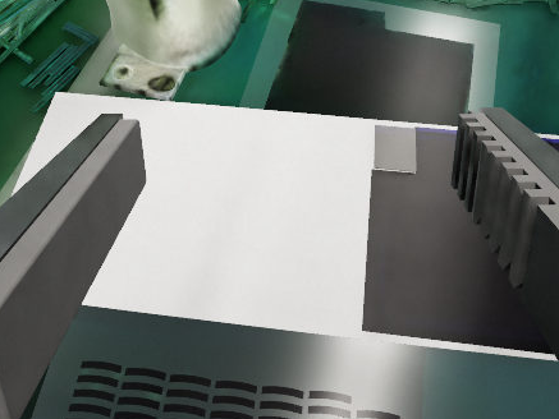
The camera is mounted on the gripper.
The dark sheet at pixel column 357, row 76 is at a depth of 29.9 centimetres.
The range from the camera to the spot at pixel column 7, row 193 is 26.3 centimetres.
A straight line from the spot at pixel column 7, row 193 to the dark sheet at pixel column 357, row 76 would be 17.8 centimetres long.
